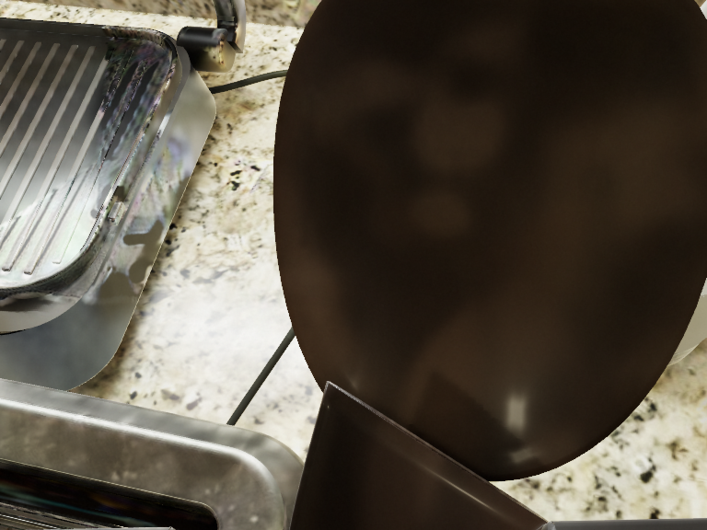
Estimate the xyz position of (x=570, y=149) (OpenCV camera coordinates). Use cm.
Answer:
(3.5, -1.9, 13.4)

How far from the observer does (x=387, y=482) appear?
0.13 m

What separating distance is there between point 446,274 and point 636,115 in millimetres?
42

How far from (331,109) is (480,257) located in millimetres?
36

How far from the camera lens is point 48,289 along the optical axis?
1.569ft

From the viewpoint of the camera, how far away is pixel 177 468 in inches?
11.26

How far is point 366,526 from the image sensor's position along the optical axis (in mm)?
127

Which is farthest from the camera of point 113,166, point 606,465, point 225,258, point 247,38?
point 247,38

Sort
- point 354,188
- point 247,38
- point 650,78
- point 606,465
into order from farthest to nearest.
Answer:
point 247,38 → point 606,465 → point 354,188 → point 650,78

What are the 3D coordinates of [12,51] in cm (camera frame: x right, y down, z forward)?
(-24.7, -15.5, 59.9)

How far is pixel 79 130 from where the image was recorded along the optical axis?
54.5cm

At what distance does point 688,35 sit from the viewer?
0.379 ft

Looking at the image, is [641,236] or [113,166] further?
[113,166]

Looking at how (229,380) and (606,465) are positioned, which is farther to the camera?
(229,380)

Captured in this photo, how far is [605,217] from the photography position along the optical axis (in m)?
0.13

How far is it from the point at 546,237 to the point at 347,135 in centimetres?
3.8

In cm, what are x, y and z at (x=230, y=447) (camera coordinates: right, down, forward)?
(-4.3, 6.4, 28.9)

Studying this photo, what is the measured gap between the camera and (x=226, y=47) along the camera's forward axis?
1.970 feet

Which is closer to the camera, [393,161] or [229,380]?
[393,161]

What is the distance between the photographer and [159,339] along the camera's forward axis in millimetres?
550

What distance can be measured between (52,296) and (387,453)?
0.40m

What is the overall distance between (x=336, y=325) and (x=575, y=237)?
0.04 metres
